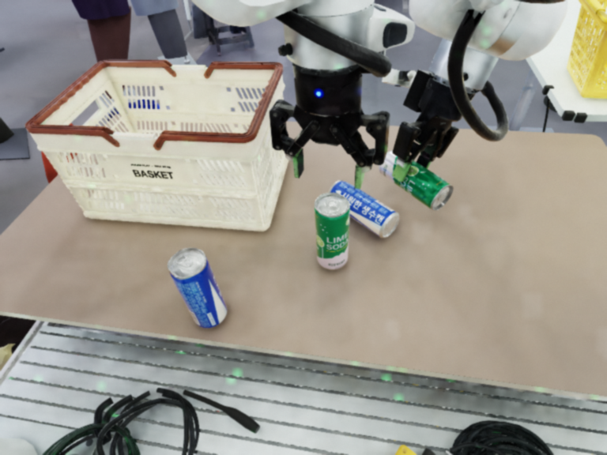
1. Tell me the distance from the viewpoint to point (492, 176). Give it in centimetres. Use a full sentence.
Point (492, 176) lies at roughly 77.6 centimeters from the camera.
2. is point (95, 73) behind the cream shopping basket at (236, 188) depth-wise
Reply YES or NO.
YES
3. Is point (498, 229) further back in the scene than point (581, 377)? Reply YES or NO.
YES
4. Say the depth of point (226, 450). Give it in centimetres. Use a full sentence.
The camera is separated from point (226, 450) by 58.0 centimeters.
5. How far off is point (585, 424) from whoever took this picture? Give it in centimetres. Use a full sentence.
From where the picture was taken, point (585, 424) is about 57.6 centimeters away.
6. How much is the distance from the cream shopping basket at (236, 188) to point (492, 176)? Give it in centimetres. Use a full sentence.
Going straight from the cream shopping basket at (236, 188) to point (492, 176) covers 52.1 centimeters.
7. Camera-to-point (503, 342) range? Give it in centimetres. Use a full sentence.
Point (503, 342) has a depth from the camera of 53.4 centimeters.
